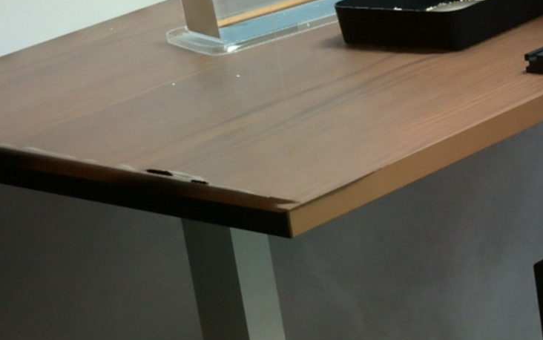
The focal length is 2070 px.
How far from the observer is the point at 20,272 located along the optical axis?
8.410ft

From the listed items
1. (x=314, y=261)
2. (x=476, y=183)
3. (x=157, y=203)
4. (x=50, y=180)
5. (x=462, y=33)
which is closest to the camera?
(x=157, y=203)

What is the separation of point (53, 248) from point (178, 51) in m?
0.363

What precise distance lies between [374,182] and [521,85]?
25.4cm

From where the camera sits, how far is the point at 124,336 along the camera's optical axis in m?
2.687

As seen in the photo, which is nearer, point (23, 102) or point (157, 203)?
point (157, 203)

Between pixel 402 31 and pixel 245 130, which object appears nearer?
pixel 245 130

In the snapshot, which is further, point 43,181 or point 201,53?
point 201,53

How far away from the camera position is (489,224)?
3146 mm

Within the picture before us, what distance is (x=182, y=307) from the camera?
9.017ft

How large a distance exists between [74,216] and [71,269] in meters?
0.068

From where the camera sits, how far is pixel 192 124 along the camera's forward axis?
2051 millimetres

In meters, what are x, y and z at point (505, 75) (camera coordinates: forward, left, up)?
(2.034, -0.230, 0.093)

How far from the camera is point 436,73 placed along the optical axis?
2.087 m

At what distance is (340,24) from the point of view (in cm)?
225.5

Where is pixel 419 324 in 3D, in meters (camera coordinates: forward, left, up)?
(3.064, -0.219, -0.229)

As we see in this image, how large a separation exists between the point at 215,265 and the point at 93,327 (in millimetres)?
473

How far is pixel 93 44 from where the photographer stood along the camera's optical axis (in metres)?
2.480

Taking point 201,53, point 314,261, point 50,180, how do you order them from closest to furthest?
point 50,180, point 201,53, point 314,261

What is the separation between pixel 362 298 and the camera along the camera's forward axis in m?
2.976

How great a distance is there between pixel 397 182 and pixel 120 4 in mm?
880

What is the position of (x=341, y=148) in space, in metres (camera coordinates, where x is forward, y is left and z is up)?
(1.882, -0.064, 0.019)

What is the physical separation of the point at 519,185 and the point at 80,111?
1.168 metres
